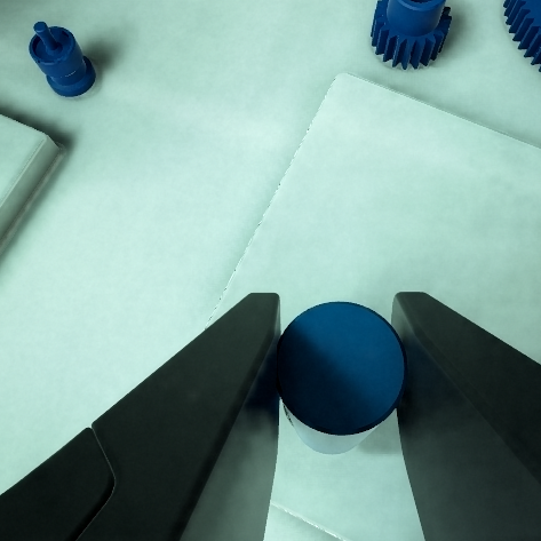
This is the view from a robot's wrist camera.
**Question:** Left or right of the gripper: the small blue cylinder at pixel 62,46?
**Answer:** left

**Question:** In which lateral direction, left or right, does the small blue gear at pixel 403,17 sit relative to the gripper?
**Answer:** right

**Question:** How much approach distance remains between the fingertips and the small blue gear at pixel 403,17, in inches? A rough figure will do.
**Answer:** roughly 4 inches

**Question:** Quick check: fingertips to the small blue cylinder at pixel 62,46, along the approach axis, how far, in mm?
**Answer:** roughly 96 millimetres

